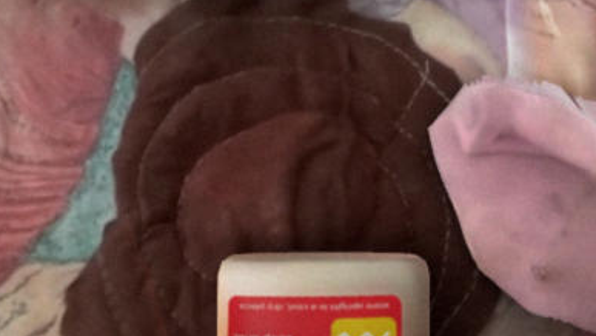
Looking from the camera, how much further away is the spot at (424, 39) than the spot at (368, 330)? No need to be exact. Reply in plain English. -> Along the depth axis, the spot at (424, 39) lies beyond the spot at (368, 330) by 0.07m.
What's the distance from my viewpoint to the spot at (180, 272)? No need to be exact. Reply in plain English. -> From the viewpoint of this photo, the spot at (180, 272) is 0.13m away.
Tell me how far into the scene the spot at (370, 91) sits, measured from the camera. No need to be exact. Reply in plain English. -> In this image, the depth of the spot at (370, 91) is roughly 0.15m.
Can you tell how far the spot at (211, 182) is from the camera? No need to be exact. Reply in plain English. -> The camera is separated from the spot at (211, 182) by 0.13m.
Estimate how far from the lens the spot at (519, 282) is. No need to be exact. Reply in plain English. -> The distance from the camera to the spot at (519, 282) is 0.13m.
I want to know how far the spot at (556, 258) is from the camera. No need to be exact. Reply in plain English. -> The spot at (556, 258) sits 0.12m from the camera.
